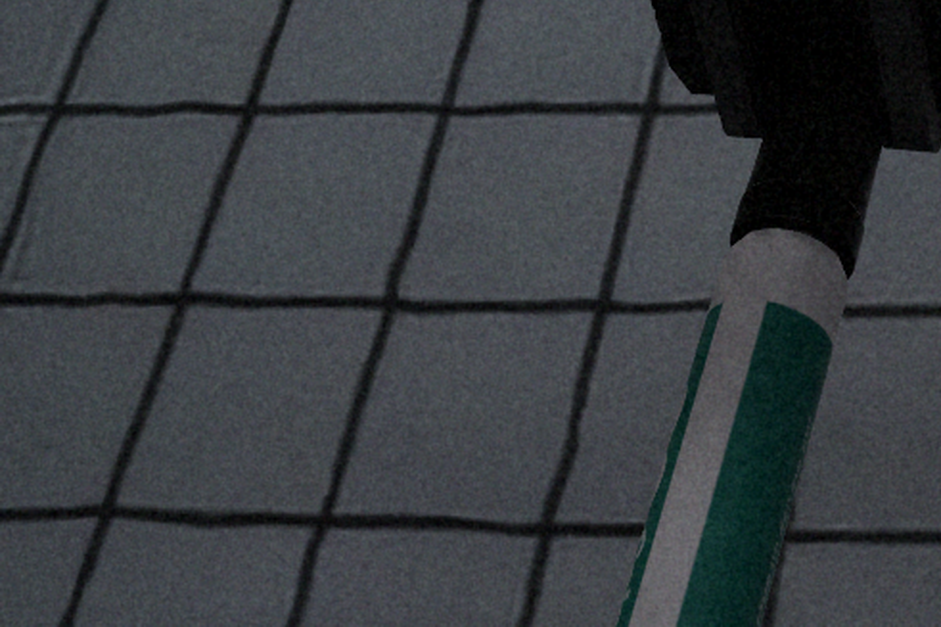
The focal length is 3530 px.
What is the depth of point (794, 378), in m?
0.42
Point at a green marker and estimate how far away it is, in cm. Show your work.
Pixel: (742, 436)
Edge pixels: (676, 418), (804, 456)
Size in pixels = √((804 - 676)² + (456 - 418)²) = 134 px
True size ≈ 1.6 cm
Distance from the camera = focal length × true size / size in pixels = 3530 × 1.6 / 134 = 42.1 cm
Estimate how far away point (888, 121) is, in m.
0.45
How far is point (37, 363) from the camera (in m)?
0.62
